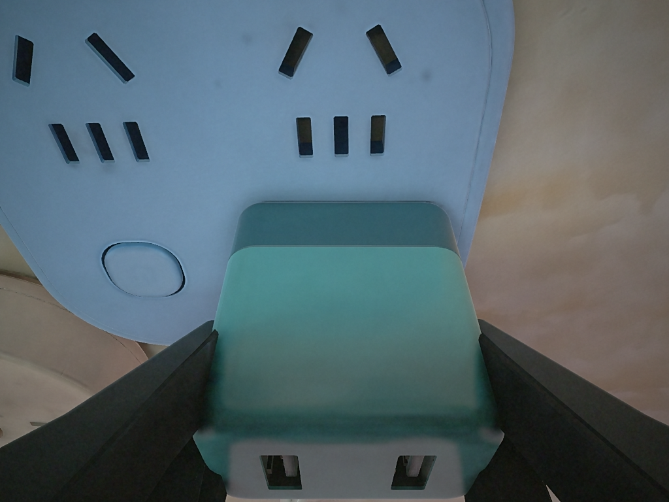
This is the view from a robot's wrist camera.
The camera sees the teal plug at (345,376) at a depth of 60 mm.
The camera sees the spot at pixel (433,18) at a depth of 67 mm.
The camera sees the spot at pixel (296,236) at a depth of 79 mm.
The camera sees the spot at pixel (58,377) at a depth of 132 mm.
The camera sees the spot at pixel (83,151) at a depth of 82 mm.
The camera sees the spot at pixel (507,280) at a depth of 149 mm.
